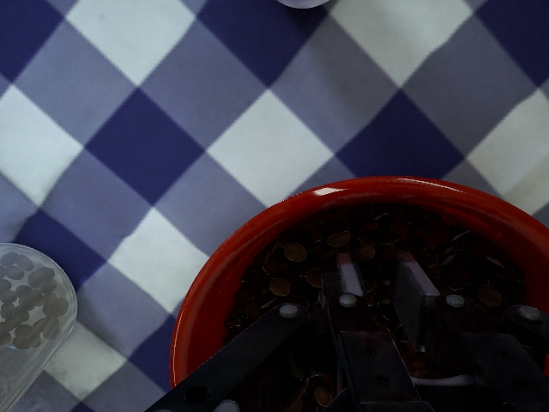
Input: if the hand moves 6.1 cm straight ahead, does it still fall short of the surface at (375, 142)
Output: nope
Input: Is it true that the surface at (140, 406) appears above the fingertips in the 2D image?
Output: nope
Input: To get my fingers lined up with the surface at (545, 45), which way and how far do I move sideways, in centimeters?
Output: 7.2 to the right
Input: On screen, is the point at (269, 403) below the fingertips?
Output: yep
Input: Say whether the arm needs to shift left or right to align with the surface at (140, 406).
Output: left
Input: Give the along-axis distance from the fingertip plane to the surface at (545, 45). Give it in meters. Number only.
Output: 0.033
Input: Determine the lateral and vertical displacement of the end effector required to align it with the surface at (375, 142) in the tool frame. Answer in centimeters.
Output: 0.4 to the right / 5.0 up
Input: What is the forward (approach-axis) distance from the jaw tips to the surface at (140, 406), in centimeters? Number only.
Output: 3.0
